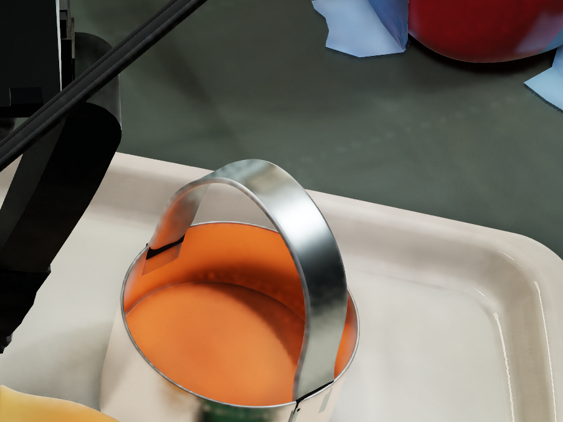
Query: Tell me how far into the scene point column 378, row 243 sits, measured from the camera.
Result: 595 millimeters
Query: Estimate the distance between the camera and point column 267, row 247.
Result: 553 millimeters
Query: Point column 449, row 261 — depth?
Result: 597 millimeters
Query: i need the depth for point column 542, row 45
Result: 655 millimeters
Query: Let me know the depth of point column 400, row 125.
Result: 638 millimeters
Query: Roughly how far is point column 437, row 345 from point column 378, row 243 in the actual scene?
Result: 32 millimeters
Query: What's the camera depth reading for point column 437, row 345?
Result: 583 millimeters
Query: how about point column 301, row 167, is it farther than 400 millimeters from the camera
Result: yep
